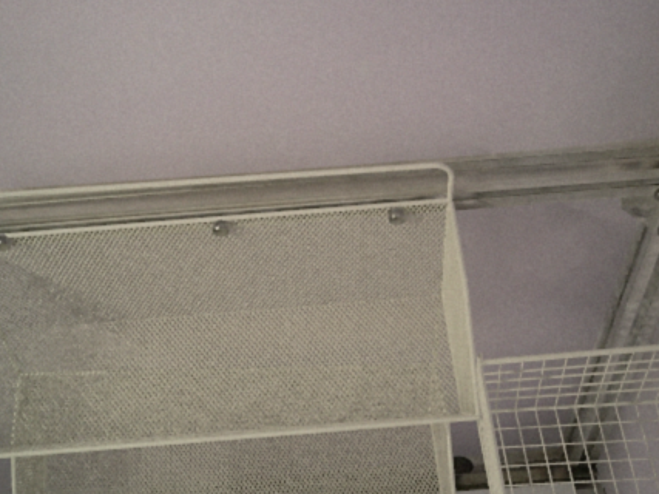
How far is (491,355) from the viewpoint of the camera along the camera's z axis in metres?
0.929

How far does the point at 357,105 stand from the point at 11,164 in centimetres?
22.2

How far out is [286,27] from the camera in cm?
61.5

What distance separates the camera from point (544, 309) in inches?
34.63

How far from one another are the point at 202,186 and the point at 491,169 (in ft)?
0.622

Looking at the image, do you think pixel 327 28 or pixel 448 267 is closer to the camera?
pixel 327 28

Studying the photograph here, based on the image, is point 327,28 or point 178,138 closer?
point 327,28

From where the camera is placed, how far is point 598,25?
2.083 ft

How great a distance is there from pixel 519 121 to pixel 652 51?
0.089 meters

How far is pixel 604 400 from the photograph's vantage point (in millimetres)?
953

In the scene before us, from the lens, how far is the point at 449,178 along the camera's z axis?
2.258 feet

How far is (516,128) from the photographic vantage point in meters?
0.699

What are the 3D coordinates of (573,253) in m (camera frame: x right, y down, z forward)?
(0.183, 0.005, 0.820)

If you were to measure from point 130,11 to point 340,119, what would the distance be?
14.9cm

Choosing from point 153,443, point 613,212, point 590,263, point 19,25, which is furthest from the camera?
point 590,263

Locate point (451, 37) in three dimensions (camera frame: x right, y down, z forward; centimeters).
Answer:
(7.0, -12.0, 63.2)

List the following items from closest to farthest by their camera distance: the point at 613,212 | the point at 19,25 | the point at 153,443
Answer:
the point at 19,25
the point at 153,443
the point at 613,212

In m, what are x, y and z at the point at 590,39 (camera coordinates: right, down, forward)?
(0.152, -0.121, 0.643)

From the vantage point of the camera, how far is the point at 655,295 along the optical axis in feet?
2.665

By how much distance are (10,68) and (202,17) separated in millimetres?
117

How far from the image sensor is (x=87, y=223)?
2.348 feet

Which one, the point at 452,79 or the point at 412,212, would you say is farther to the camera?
the point at 412,212
